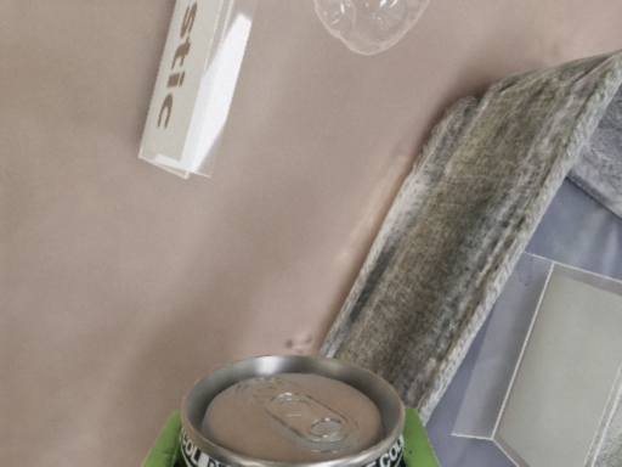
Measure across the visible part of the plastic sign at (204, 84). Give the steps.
Real size ≈ 3.4 cm
Endpoints: (158, 73), (233, 92)
Size in pixels = √((233 - 158)² + (92 - 73)²) = 77 px
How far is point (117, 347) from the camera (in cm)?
24.0
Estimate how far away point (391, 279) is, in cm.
25.9
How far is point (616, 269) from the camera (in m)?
0.338
